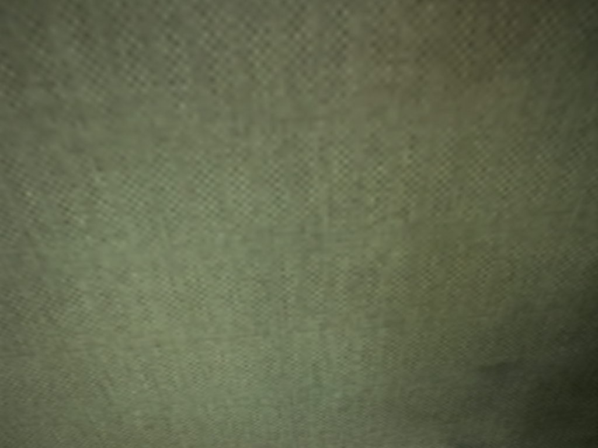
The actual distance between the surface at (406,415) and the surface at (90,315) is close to 167 mm.
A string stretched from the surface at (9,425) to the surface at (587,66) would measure 278 mm.
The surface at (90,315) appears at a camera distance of 233 mm.
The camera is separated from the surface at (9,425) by 284 mm.
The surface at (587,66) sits 174 mm from the camera.
